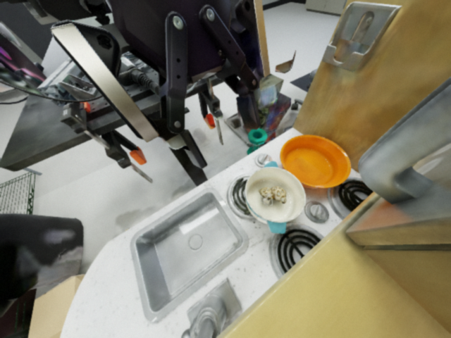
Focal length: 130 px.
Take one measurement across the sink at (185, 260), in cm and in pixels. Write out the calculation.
Real span ≈ 18.8 cm
Edges: (157, 219), (202, 285)
Span in the image = √((202 - 157)² + (285 - 219)²) = 80 px
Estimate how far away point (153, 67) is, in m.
0.093
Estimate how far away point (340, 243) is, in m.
0.088
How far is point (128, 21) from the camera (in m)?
0.071
